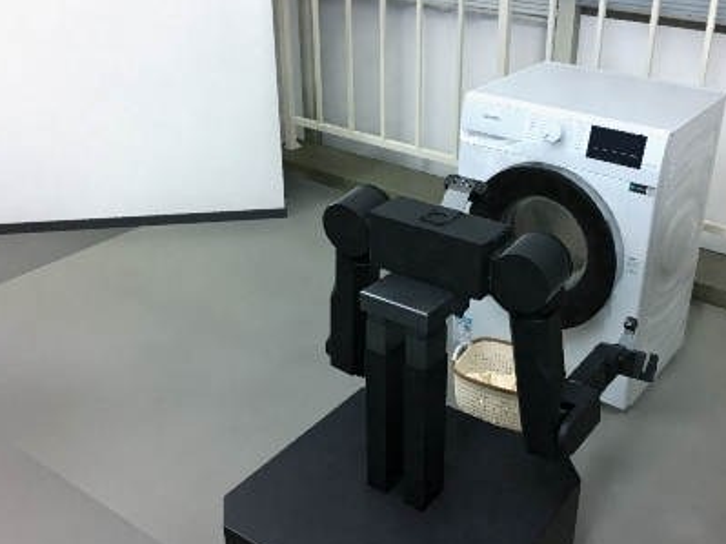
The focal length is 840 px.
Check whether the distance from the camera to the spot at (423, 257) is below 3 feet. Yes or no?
no
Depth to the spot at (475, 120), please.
roughly 7.8 feet
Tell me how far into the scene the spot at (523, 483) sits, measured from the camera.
roughly 6.0 feet
